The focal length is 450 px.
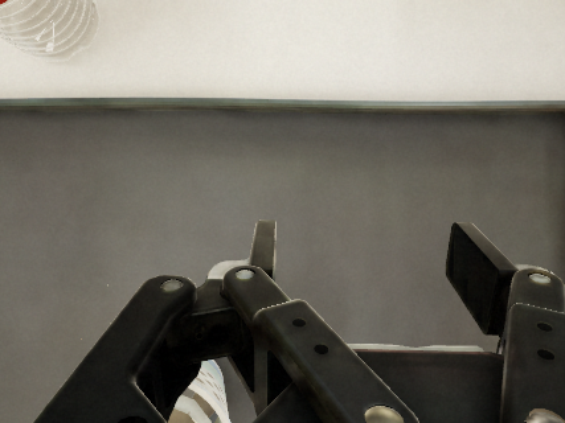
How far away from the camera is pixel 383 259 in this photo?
0.338 meters

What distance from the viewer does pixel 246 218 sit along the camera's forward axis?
334 mm

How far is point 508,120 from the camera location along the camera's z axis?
0.339 m

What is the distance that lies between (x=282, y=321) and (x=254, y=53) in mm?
281

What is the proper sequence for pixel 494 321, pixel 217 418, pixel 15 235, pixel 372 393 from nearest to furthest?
pixel 372 393, pixel 494 321, pixel 217 418, pixel 15 235

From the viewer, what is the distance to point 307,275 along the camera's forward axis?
1.104 ft

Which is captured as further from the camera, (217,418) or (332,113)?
(332,113)

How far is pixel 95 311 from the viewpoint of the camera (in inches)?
13.07

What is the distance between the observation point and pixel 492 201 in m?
0.340

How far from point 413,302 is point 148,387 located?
0.275 meters

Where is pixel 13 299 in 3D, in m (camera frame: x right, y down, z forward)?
(-0.198, 0.065, 0.330)

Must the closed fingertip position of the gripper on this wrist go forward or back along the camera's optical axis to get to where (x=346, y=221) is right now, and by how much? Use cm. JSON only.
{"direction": "forward", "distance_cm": 16.6}

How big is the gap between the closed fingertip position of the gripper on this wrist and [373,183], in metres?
0.173

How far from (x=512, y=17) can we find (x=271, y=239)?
1.003ft

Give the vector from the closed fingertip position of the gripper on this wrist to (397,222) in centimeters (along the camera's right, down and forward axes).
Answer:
(5.7, -0.2, 16.7)

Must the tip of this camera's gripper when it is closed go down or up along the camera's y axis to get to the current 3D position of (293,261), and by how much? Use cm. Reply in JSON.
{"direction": "down", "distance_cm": 2.7}

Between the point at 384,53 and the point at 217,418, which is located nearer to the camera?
the point at 217,418

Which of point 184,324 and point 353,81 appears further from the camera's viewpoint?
point 353,81

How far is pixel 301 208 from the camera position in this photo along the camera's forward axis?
336 mm

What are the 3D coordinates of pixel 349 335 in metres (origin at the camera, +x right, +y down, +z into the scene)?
(0.050, 0.092, 0.338)

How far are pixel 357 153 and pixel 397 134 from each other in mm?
33

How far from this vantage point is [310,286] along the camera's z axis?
1.104ft

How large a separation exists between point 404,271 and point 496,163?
106mm

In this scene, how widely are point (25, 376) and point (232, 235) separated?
0.185 metres

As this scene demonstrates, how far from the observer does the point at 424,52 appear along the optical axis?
340mm

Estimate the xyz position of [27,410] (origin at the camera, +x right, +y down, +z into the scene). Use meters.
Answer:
(-0.189, 0.147, 0.331)

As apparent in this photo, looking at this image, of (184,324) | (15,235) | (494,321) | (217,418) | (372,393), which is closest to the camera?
(372,393)
